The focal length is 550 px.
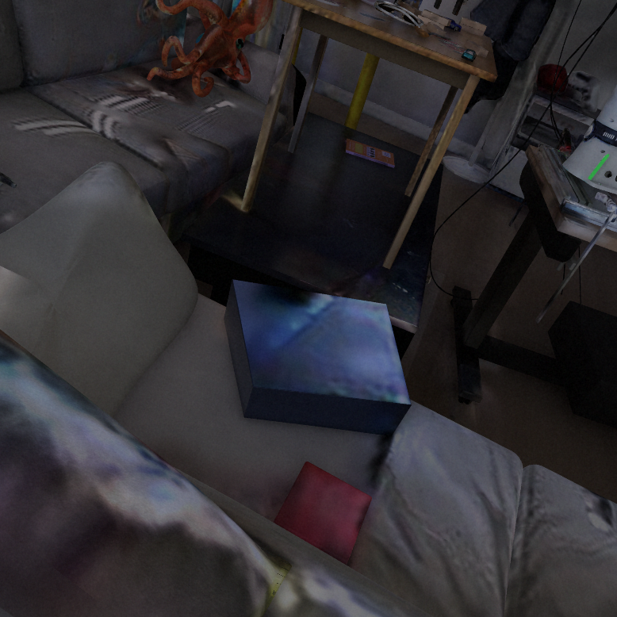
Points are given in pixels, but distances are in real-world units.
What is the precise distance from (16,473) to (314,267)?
3.323ft

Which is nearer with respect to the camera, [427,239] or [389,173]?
[427,239]

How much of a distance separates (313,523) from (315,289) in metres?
0.615

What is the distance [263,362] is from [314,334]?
12.9cm

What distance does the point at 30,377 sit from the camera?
508 mm

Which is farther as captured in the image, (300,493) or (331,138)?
(331,138)

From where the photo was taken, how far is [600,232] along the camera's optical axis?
129.4cm

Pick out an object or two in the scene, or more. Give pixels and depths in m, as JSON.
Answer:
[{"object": "blue box", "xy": [283, 358], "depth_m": 1.002}, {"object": "barrier post", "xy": [351, 124], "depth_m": 2.601}]

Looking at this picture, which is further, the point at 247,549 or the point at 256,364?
the point at 256,364

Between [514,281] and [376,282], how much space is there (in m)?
0.544

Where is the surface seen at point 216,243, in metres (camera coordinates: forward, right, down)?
(1.335, -0.220, -0.156)

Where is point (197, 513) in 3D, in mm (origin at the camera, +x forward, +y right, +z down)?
(477, -95, 176)

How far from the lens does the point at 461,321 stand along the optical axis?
1.959 metres

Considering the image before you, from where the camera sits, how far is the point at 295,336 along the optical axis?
1.047m

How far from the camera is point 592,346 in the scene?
1.764 m

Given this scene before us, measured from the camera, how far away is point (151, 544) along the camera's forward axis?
0.418 meters

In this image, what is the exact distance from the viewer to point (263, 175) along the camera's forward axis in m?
1.703

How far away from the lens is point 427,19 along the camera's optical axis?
1.429 metres
